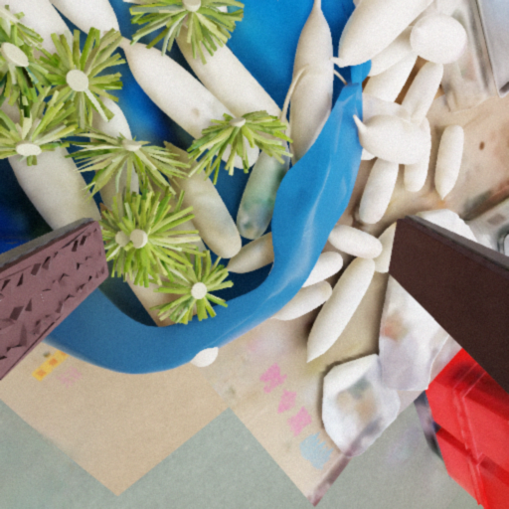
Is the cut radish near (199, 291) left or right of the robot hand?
Going by the photo, left.
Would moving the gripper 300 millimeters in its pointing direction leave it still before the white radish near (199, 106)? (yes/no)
Yes.
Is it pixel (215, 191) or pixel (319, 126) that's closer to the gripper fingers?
That's pixel (215, 191).
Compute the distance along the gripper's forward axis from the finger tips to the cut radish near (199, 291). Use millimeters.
It's 265 millimeters.
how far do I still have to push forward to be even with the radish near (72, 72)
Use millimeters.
It's 297 millimeters.
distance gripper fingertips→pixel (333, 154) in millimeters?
That's about 401 millimeters.
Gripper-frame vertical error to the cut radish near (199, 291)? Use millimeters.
The up/down move of the end effector in its own frame that lines it up with the cut radish near (199, 291) is 161 millimeters down.
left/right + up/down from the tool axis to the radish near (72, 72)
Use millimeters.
Correction is 201 millimeters left and 101 millimeters up.
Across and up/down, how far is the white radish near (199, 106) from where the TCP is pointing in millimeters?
The move is 72 millimeters left and 72 millimeters up.
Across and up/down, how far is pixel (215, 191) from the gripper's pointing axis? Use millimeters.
To line the gripper up with pixel (215, 191) in its own frame, it should move 55 millimeters left and 43 millimeters down.
